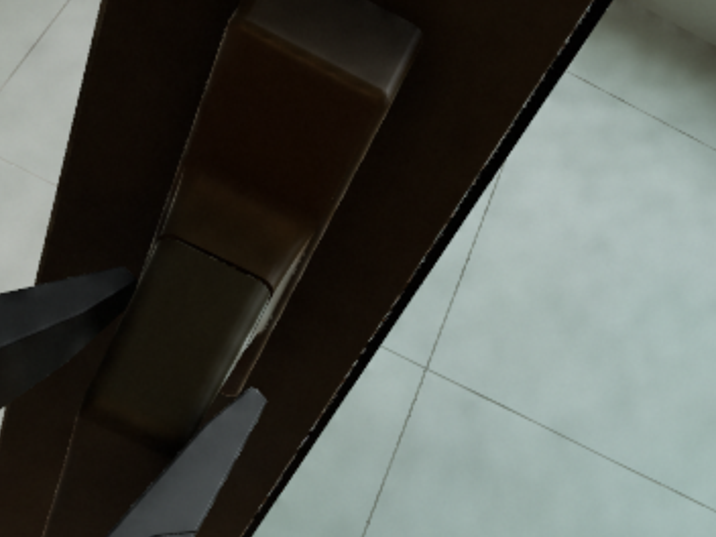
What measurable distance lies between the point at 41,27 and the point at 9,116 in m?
0.152

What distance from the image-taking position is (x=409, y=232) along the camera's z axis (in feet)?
0.884

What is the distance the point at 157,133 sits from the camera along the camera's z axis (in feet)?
0.894

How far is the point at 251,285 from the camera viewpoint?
24.1 centimetres

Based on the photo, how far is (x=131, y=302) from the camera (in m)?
0.239

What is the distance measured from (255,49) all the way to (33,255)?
4.311 ft

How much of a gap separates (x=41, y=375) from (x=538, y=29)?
108mm

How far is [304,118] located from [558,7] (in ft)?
0.153

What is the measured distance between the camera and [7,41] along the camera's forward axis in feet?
5.380

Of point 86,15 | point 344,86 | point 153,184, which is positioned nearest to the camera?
point 344,86

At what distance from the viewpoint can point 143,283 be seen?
23.9 cm

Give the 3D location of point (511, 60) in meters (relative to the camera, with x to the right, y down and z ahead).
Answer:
(0.027, -0.036, 0.228)

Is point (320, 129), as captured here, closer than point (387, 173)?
Yes

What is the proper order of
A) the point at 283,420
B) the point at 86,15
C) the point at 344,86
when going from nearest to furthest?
the point at 344,86 < the point at 283,420 < the point at 86,15

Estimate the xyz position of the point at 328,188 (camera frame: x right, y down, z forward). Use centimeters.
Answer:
(-0.5, -1.4, 23.6)

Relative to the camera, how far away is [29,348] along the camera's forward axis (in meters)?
0.228

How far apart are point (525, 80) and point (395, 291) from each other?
0.070 meters

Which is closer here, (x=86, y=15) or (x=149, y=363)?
(x=149, y=363)

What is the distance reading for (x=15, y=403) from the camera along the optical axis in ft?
1.239

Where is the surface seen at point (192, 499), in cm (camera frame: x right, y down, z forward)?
(-2.7, 3.8, 21.6)

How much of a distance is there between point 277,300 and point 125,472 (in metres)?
0.046

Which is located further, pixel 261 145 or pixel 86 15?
pixel 86 15

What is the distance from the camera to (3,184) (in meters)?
1.526
